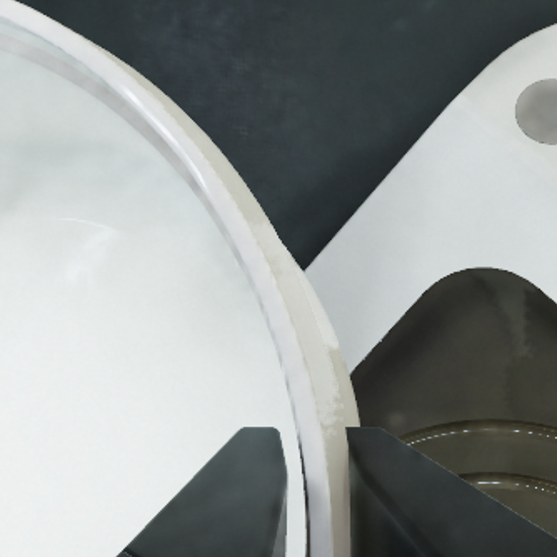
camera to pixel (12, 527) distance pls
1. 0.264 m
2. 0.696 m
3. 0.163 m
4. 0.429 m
3
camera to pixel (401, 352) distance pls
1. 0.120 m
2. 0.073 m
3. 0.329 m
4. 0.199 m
4
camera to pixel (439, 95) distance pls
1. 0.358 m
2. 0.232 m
2
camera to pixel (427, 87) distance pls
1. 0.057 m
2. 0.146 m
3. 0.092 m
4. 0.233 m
4
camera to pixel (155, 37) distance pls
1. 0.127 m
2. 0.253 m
2
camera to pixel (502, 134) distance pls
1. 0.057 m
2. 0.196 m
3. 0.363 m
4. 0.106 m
2
